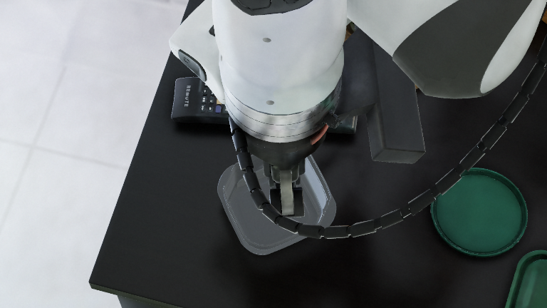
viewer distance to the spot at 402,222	1.07 m
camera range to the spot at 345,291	1.04 m
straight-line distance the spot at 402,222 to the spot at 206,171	0.19 m
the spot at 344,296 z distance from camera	1.04 m
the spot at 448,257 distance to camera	1.05 m
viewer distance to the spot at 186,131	1.11 m
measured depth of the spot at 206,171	1.09 m
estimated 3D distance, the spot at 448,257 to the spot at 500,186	0.09 m
